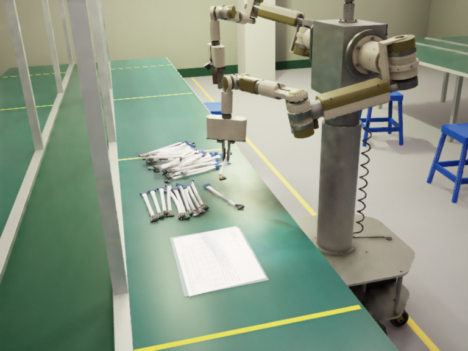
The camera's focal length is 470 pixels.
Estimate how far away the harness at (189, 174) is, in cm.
202.8
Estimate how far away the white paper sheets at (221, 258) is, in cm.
136.2
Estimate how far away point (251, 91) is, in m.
1.62
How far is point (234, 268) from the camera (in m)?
1.31
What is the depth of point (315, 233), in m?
2.23
